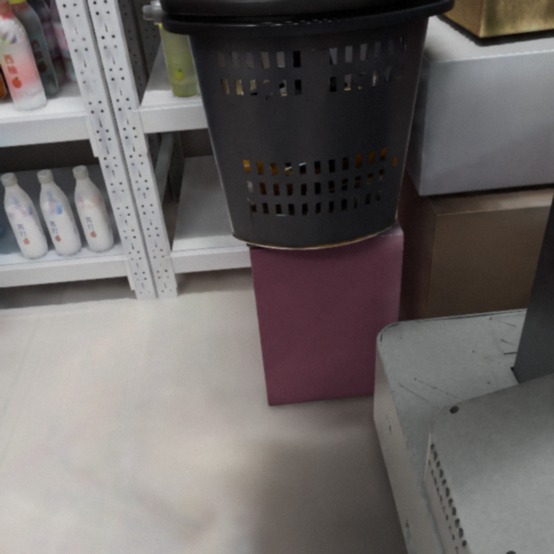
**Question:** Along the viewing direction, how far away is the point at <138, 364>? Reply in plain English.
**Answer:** Roughly 135.3cm.

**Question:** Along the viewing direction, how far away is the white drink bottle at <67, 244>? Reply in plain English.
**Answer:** Roughly 144.9cm.

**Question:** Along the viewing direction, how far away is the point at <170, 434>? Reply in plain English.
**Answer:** Roughly 119.7cm.

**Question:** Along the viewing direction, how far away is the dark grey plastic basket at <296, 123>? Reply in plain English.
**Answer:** Roughly 80.8cm.

